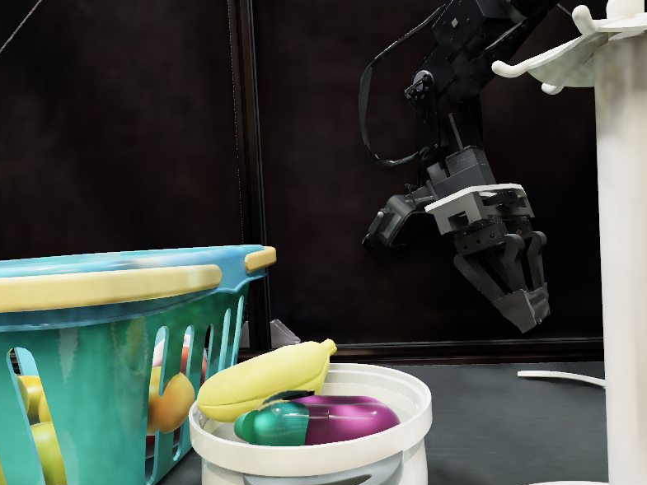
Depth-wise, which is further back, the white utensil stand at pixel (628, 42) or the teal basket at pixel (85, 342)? the teal basket
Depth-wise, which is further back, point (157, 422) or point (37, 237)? point (37, 237)
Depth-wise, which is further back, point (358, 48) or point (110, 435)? point (358, 48)
